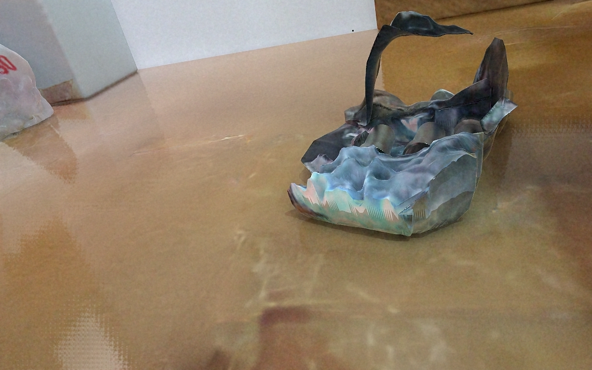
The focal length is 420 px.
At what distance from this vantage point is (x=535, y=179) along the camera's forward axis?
35.5cm

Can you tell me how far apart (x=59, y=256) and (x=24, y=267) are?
0.033m

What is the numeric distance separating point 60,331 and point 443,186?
29.7cm

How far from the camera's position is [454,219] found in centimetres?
32.5

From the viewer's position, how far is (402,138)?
18.08 inches

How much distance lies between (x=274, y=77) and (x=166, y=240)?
508 millimetres

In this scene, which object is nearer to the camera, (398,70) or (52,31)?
(398,70)

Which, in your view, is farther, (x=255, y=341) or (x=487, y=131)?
(x=487, y=131)

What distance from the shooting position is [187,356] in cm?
26.8

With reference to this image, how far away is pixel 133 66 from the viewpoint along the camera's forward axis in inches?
46.53

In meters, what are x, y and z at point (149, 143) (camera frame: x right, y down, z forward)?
(-0.221, -0.062, 0.640)

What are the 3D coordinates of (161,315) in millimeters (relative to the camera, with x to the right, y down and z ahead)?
(-97, 94, 306)

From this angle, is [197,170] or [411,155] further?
[197,170]

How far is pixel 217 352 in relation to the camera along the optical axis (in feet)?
0.871

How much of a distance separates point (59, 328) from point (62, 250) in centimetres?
12.1

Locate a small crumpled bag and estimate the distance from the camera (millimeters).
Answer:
(364, 197), 315 millimeters

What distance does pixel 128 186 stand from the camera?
518 millimetres

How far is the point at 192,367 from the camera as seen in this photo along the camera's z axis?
0.260 m
